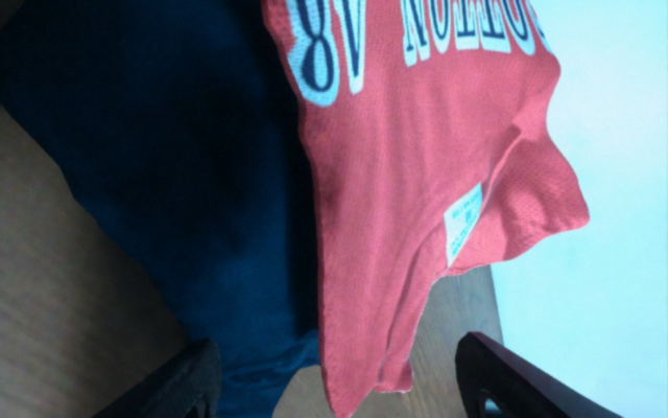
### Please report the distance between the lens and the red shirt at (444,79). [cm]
18.2 cm.

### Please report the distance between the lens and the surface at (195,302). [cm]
16.1 cm.

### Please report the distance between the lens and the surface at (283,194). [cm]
17.6 cm.

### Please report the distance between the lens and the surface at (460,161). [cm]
20.0 cm.

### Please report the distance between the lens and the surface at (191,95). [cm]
14.2 cm.

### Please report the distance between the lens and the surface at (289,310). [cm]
19.2 cm.

